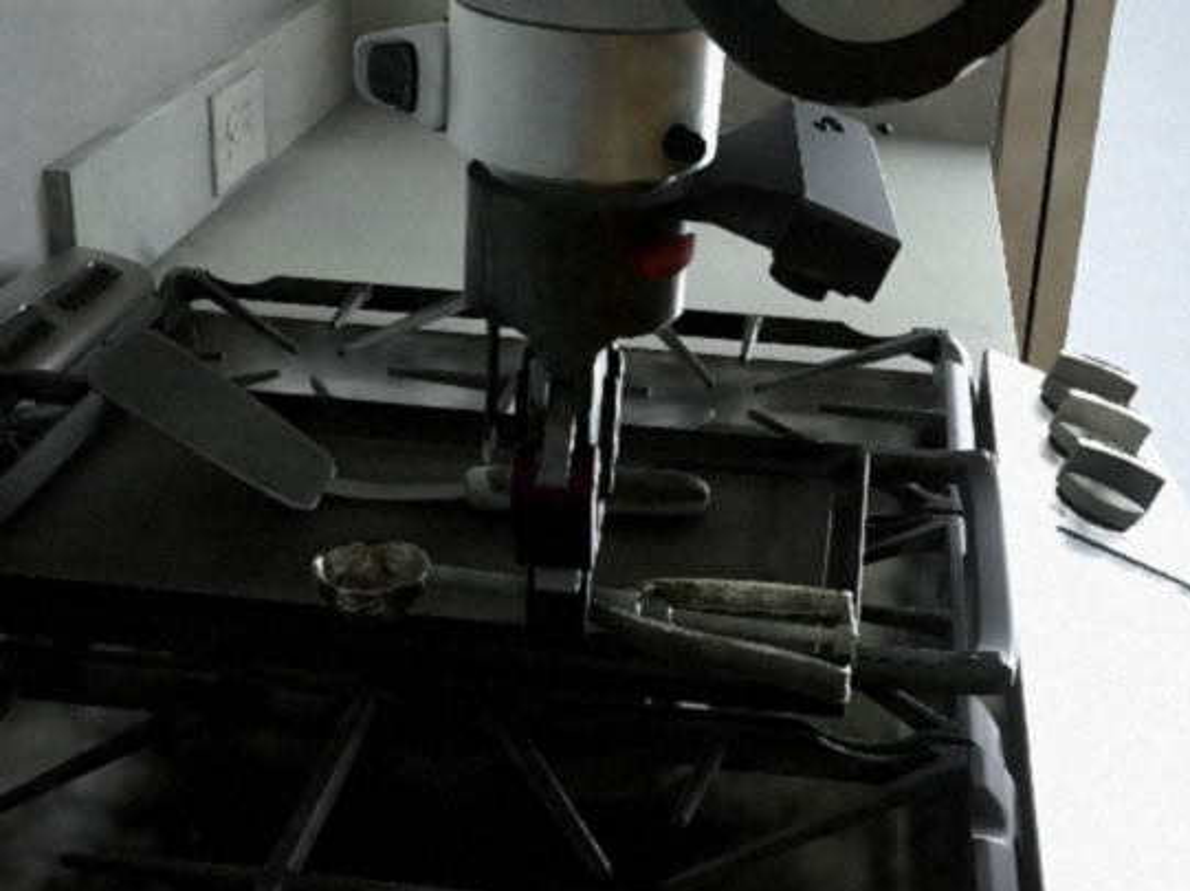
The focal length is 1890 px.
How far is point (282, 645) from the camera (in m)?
0.786
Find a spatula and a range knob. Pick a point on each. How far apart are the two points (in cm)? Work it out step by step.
Spatula: pixel (181, 414), depth ≈ 87.6 cm
Range knob: pixel (1133, 485), depth ≈ 102.5 cm
Offset in the image plane ≈ 47.6 cm
Depth offset = 102.5 - 87.6 = 14.9 cm
Total distance = sqrt(offset in the image plane^2 + depth offset^2) = sqrt(47.6^2 + 14.9^2) = 49.9 cm
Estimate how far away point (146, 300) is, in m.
1.174
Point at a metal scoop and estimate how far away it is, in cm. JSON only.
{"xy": [614, 610], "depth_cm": 68.5}
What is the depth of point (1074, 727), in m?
0.812
